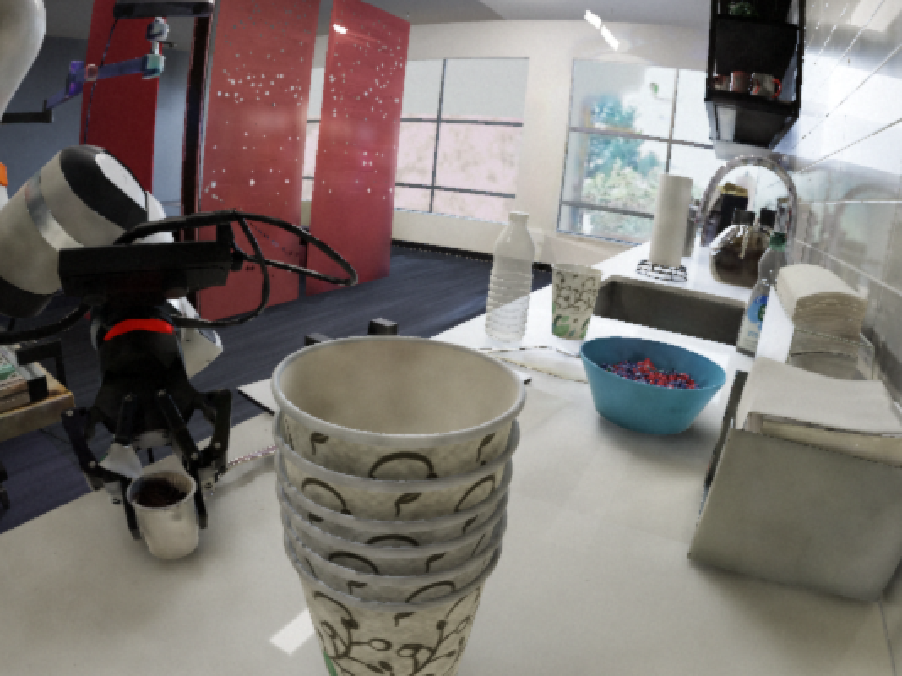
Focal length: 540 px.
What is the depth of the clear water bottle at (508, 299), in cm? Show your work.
Actual size: about 18.4 cm
Edges: (503, 343), (518, 221)
Size in the image = sqrt((518 - 503)^2 + (343 - 221)^2) = 123 px
Depth = focal length * actual size / size in the image = 540 * 18.4 / 123 = 80.8 cm
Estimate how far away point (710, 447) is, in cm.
54.4
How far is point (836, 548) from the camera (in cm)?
30.5
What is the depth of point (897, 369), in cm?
43.5
